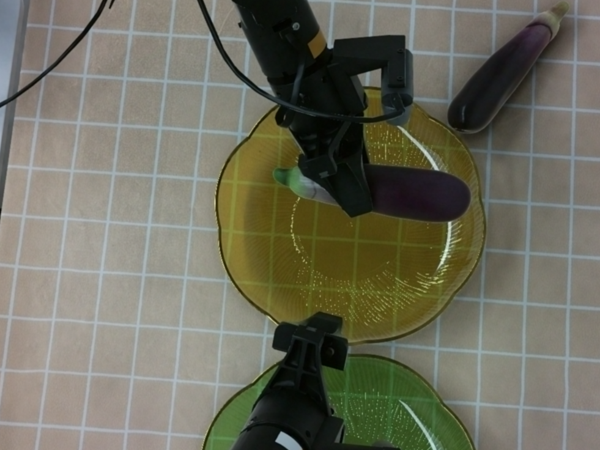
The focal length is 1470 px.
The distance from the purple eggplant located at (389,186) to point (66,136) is 0.35 metres.
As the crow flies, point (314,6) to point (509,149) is 0.24 metres.
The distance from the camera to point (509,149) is 1.40 metres.
